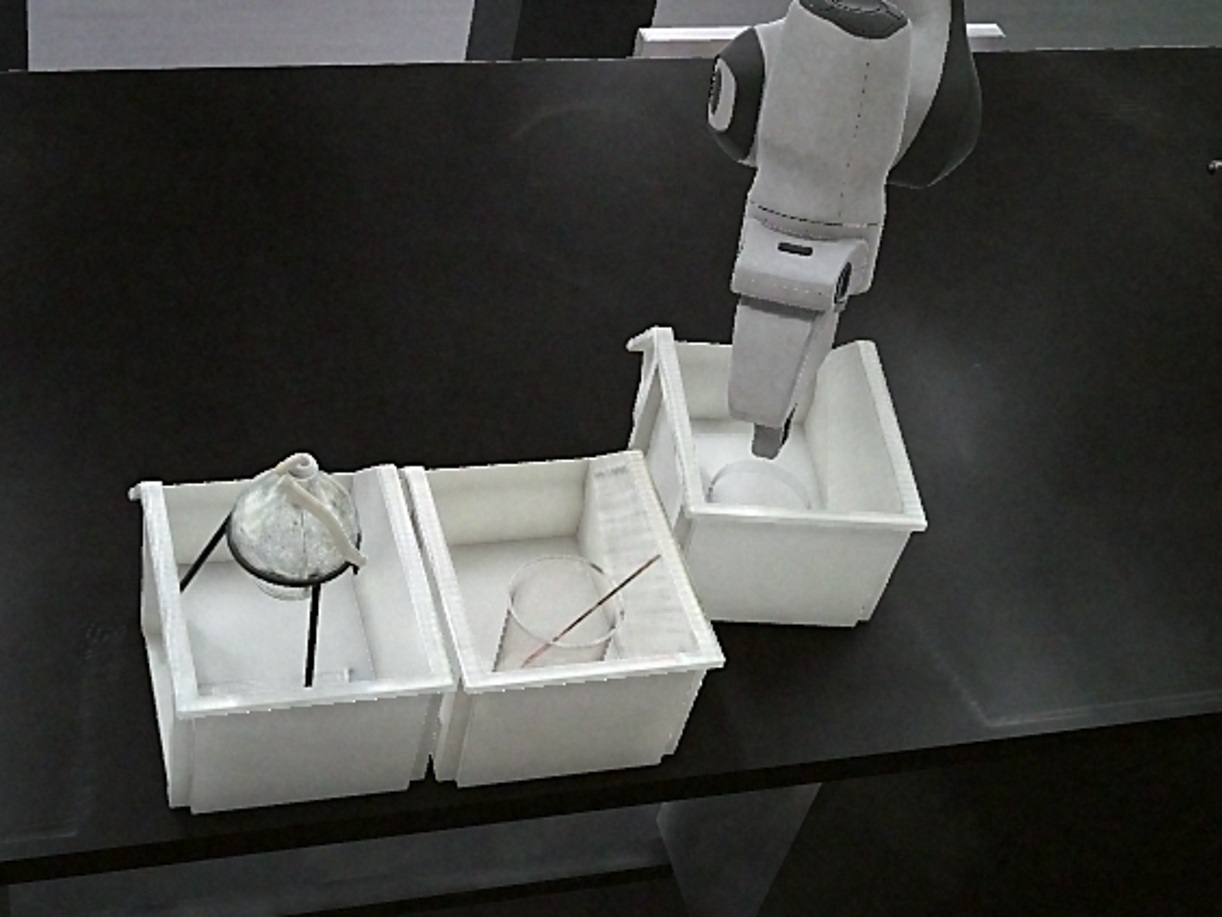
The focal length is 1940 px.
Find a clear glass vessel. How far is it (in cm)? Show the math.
Pixel: (280, 523)
Edge pixels: (232, 533), (354, 504)
Size in pixels = √((354 − 232)² + (533 − 504)²) = 125 px
Actual size ≈ 7.3 cm
Depth = focal length × actual size / size in pixels = 1940 × 7.3 / 125 = 113.3 cm
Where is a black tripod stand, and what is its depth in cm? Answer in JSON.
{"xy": [317, 597], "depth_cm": 113.5}
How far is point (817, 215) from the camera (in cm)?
121.0
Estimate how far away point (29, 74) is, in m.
1.620
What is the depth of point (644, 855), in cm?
210.1
